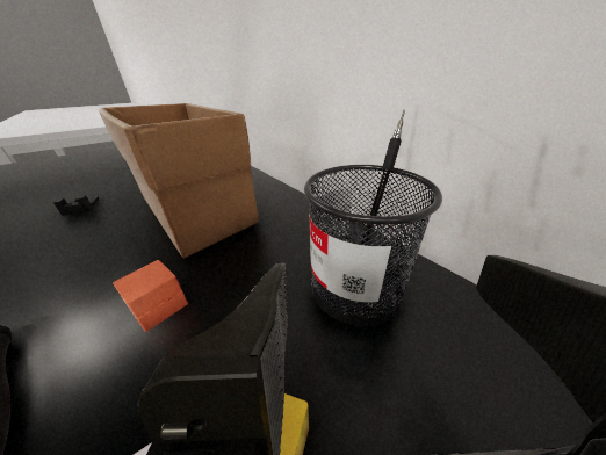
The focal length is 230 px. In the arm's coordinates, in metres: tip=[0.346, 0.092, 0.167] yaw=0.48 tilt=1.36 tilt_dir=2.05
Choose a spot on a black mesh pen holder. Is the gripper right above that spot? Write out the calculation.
Black mesh pen holder: pixel (356, 289)
Spot straight below the gripper: (367, 356)
Offset right in the image: about -0.007 m
Offset up in the image: about 0.023 m
Image right, in the arm's axes = (cos(yaw), sin(yaw)) = (cos(0.48), sin(0.48)) = (0.887, 0.462)
Image up, in the arm's axes = (-sin(yaw), cos(yaw)) = (-0.462, 0.887)
Move = offset right * image right + offset up * image up = -0.007 * (0.887, 0.462) + 0.023 * (-0.462, 0.887) = (-0.017, 0.017) m
Goal = tip + move = (0.346, 0.092) + (-0.017, 0.017) = (0.329, 0.109) m
Length of the move = sqrt((-0.017)^2 + 0.017^2) = 0.024 m
Lined up (within 0.02 m)? 0.024 >= 0.02, so no
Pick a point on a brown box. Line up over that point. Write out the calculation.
Brown box: pixel (211, 168)
Spot straight below the gripper: (367, 356)
Offset right in the image: about -0.128 m
Offset up in the image: about 0.143 m
Image right, in the arm's axes = (cos(yaw), sin(yaw)) = (cos(0.48), sin(0.48)) = (0.887, 0.462)
Image up, in the arm's axes = (-sin(yaw), cos(yaw)) = (-0.462, 0.887)
Move = offset right * image right + offset up * image up = -0.128 * (0.887, 0.462) + 0.143 * (-0.462, 0.887) = (-0.180, 0.068) m
Goal = tip + move = (0.346, 0.092) + (-0.180, 0.068) = (0.166, 0.160) m
Length of the move = sqrt((-0.180)^2 + 0.068^2) = 0.192 m
Lined up already (within 0.02 m)? 0.192 >= 0.02, so no
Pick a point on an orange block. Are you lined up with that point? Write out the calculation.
Orange block: pixel (163, 296)
Spot straight below the gripper: (367, 356)
Offset right in the image: about -0.154 m
Offset up in the image: about 0.043 m
Image right, in the arm's axes = (cos(yaw), sin(yaw)) = (cos(0.48), sin(0.48)) = (0.887, 0.462)
Image up, in the arm's axes = (-sin(yaw), cos(yaw)) = (-0.462, 0.887)
Move = offset right * image right + offset up * image up = -0.154 * (0.887, 0.462) + 0.043 * (-0.462, 0.887) = (-0.156, -0.033) m
Goal = tip + move = (0.346, 0.092) + (-0.156, -0.033) = (0.190, 0.059) m
Length of the move = sqrt((-0.156)^2 + (-0.033)^2) = 0.159 m
Lined up (within 0.02 m)? 0.159 >= 0.02, so no
